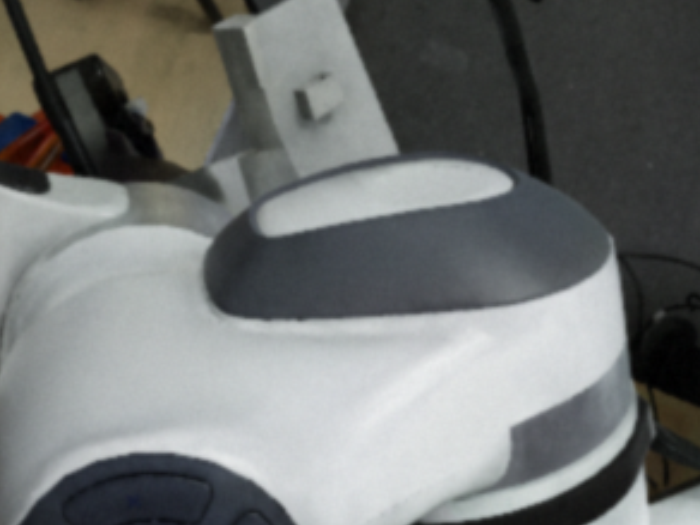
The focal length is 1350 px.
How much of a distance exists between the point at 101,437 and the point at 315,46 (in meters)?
0.189

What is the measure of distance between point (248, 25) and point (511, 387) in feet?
0.532

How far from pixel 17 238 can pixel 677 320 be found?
152.8 centimetres

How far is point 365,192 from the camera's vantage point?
361 millimetres

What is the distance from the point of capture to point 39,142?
77.4 cm

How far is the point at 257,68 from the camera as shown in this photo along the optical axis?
436mm

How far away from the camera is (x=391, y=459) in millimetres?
317

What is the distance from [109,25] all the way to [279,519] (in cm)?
71.6

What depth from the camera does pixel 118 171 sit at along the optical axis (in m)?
0.486

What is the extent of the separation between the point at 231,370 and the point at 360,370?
3.1 cm

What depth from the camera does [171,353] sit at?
0.324 m

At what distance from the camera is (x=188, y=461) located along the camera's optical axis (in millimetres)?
293

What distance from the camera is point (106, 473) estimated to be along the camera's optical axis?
294 millimetres

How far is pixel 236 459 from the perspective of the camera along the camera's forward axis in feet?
0.967

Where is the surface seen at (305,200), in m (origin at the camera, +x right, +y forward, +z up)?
(-0.012, 0.365, 0.017)

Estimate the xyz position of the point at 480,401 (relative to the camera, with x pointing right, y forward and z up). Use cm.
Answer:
(3.2, 32.8, -3.4)

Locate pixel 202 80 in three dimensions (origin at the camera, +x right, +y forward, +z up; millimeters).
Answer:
(-102, 957, 126)

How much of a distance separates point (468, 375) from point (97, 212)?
0.143 m
